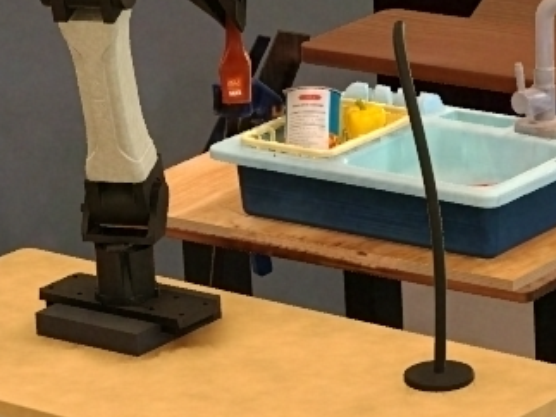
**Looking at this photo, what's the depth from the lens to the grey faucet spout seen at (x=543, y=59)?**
4.21 m

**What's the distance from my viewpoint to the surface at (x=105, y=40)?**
3.85 m

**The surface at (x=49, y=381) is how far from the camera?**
3.87 m

